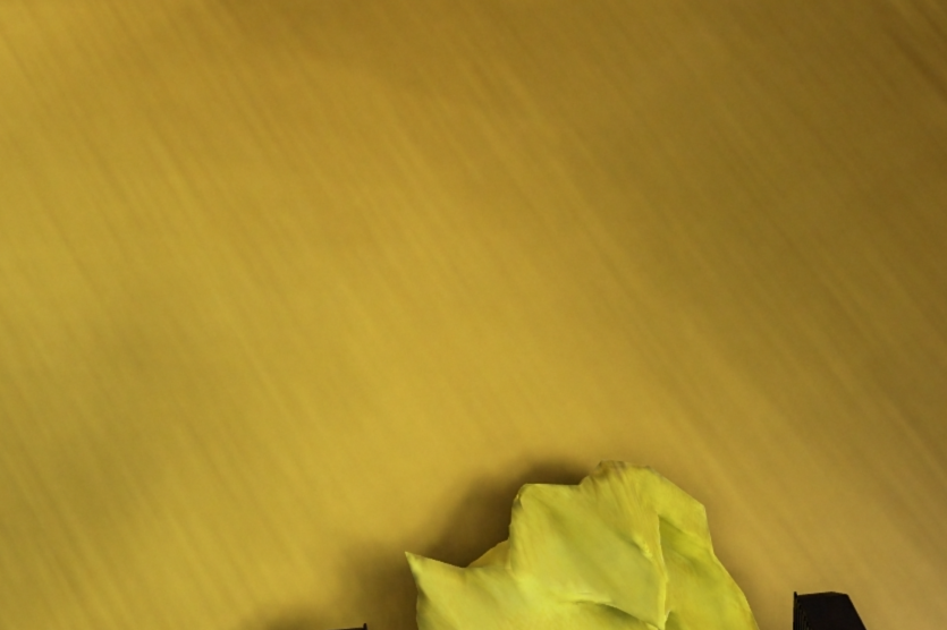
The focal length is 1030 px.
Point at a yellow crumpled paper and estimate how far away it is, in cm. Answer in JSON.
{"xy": [616, 592], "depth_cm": 16.3}
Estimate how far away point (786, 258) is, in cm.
21.6
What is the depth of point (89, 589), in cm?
20.1
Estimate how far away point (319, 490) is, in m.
0.20
